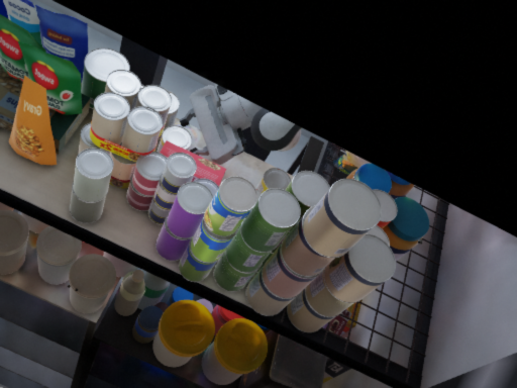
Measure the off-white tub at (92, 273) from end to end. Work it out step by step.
Real span ≈ 12.9 cm
Endpoints: (68, 276), (116, 276)
Span in pixels = 116 - 68 = 48 px
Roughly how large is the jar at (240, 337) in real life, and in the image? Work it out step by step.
Real span ≈ 16.6 cm
Endpoints: (240, 318), (240, 373)
Span in pixels = 373 - 318 = 55 px
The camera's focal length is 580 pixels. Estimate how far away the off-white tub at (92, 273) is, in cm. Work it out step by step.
Distance from the camera = focal length × real span / span in pixels = 580 × 12.9 / 48 = 155.9 cm
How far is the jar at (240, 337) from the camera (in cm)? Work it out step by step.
Distance from the camera = focal length × real span / span in pixels = 580 × 16.6 / 55 = 175.1 cm
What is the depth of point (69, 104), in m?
1.322
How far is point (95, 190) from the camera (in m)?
1.194
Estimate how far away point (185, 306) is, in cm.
179.2
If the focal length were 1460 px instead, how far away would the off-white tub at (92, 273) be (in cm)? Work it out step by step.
Distance from the camera = focal length × real span / span in pixels = 1460 × 12.9 / 48 = 392.4 cm
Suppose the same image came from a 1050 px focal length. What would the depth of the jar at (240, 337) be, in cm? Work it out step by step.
Distance from the camera = focal length × real span / span in pixels = 1050 × 16.6 / 55 = 316.9 cm
